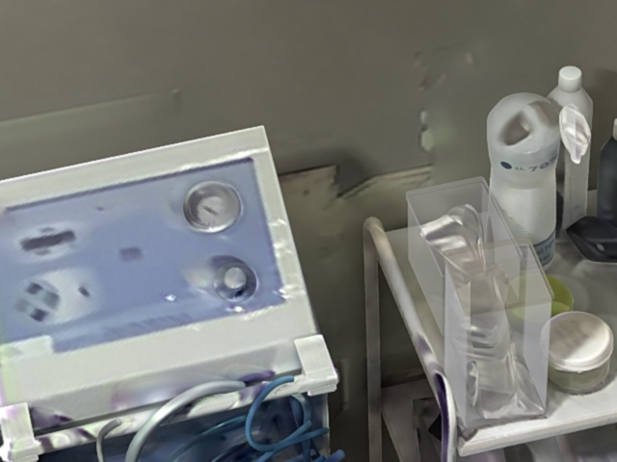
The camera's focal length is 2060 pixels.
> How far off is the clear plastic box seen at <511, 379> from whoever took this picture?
approximately 7.9 ft
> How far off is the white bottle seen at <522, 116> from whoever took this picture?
approximately 8.1 ft
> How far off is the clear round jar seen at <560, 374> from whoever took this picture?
approximately 8.1 ft
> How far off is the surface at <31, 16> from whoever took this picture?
approximately 7.7 ft
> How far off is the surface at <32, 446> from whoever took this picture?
approximately 7.2 ft
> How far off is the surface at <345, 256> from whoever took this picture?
approximately 8.9 ft
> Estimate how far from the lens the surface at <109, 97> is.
approximately 8.1 ft
